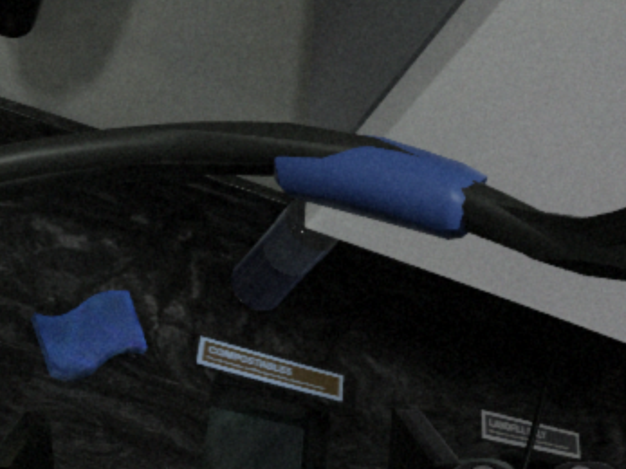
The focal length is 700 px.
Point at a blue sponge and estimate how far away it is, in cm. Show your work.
Location: (64, 338)
Edges: (41, 351), (138, 319)
Apparent size = √((138 - 41)² + (351 - 319)²) = 102 px
True size ≈ 10.9 cm
Depth = focal length × true size / apparent size = 700 × 10.9 / 102 = 74.8 cm
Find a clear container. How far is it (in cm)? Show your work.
Location: (282, 260)
Edges: (260, 239), (301, 279)
Apparent size = √((301 - 260)² + (279 - 239)²) = 57 px
True size ≈ 6.2 cm
Depth = focal length × true size / apparent size = 700 × 6.2 / 57 = 76.1 cm
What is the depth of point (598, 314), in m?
0.308
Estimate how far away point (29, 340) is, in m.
0.696
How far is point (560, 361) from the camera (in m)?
0.969
